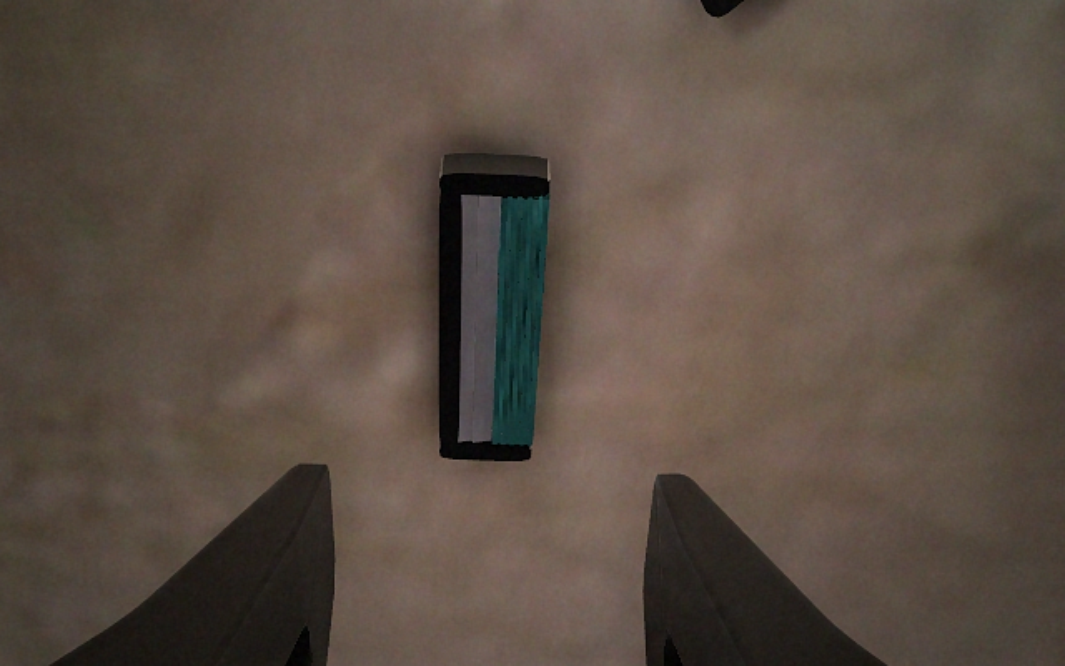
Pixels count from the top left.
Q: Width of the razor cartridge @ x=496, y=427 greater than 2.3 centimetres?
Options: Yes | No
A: No
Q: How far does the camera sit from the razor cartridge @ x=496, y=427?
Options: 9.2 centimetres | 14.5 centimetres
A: 14.5 centimetres
